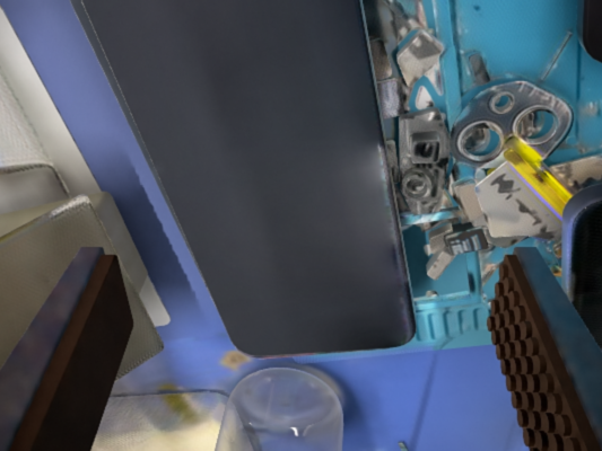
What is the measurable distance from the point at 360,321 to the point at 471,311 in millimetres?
57

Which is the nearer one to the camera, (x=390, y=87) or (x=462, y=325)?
(x=390, y=87)

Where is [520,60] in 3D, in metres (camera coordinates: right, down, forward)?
(0.068, -0.051, 0.183)

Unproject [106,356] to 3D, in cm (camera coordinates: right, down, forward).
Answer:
(-3.7, 2.5, 11.5)

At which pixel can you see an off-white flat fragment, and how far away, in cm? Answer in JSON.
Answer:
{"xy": [541, 217], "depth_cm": 20.7}

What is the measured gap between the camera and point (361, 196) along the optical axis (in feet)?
0.613

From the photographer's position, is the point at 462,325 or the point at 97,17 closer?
the point at 97,17

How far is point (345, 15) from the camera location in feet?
0.504

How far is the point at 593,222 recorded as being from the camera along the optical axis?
19.2cm

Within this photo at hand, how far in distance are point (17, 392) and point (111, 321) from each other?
1.07 inches

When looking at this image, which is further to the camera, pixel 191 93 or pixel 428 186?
pixel 428 186

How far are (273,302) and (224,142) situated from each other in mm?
67

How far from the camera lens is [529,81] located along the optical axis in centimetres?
18.7

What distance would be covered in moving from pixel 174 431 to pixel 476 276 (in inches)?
6.30

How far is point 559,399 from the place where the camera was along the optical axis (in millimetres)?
92

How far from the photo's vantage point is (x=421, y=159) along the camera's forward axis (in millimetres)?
195

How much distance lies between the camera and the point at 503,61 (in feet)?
0.604

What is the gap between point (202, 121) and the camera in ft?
0.584
